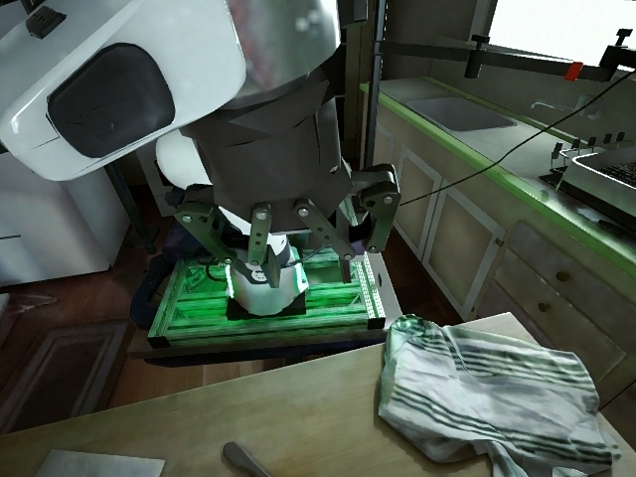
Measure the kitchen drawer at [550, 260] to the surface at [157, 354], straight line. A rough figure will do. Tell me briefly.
They're about 115 cm apart.
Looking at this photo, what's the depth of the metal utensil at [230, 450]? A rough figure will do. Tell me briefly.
It's roughly 46 cm from the lens.
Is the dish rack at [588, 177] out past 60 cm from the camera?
yes
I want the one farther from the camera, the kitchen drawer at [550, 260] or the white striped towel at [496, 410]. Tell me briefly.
Farther: the kitchen drawer
